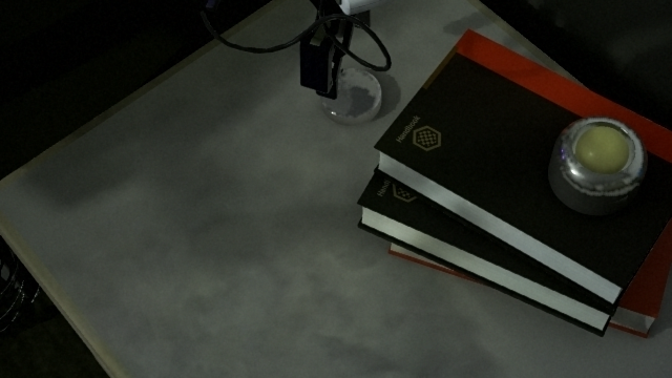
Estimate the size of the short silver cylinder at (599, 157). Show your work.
Real size ≈ 8.1 cm
Edge pixels: (586, 214), (610, 117)
Size in pixels = sqrt((610 - 586)^2 + (214 - 117)^2) = 100 px
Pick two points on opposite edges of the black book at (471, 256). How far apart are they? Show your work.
Real size ≈ 24.0 cm
Edge pixels: (360, 197), (606, 327)
Size in pixels = sqrt((606 - 360)^2 + (327 - 197)^2) = 278 px
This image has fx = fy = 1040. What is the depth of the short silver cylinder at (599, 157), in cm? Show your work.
Depth = focal length * real size / size in pixels = 1040 * 8.1 / 100 = 84.2 cm
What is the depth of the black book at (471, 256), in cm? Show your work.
Depth = focal length * real size / size in pixels = 1040 * 24.0 / 278 = 89.8 cm
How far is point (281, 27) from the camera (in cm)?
113.0
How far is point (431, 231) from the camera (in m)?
0.900
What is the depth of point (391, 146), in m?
0.893
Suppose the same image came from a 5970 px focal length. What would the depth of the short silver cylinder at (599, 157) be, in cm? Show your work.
Depth = focal length * real size / size in pixels = 5970 * 8.1 / 100 = 483.6 cm
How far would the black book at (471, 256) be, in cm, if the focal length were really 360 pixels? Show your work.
Depth = focal length * real size / size in pixels = 360 * 24.0 / 278 = 31.1 cm
